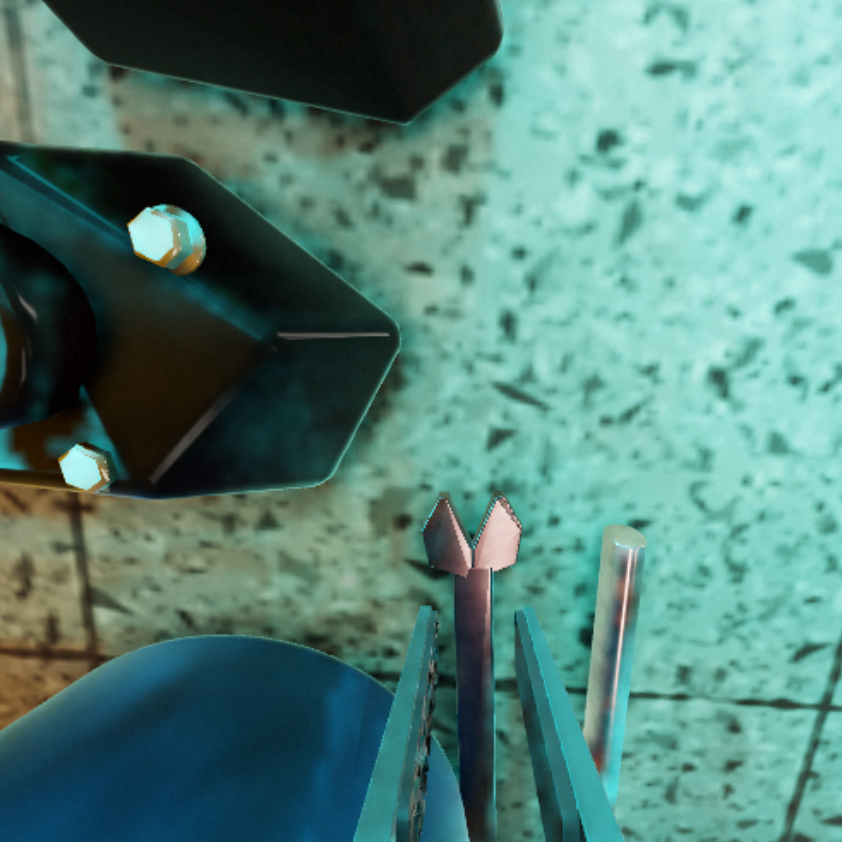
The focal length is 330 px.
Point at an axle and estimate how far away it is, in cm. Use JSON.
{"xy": [606, 724], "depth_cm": 12.1}
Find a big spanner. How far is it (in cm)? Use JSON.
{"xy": [438, 530], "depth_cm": 11.9}
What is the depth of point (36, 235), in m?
0.060
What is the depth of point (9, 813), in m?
0.070
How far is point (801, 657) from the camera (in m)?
0.134
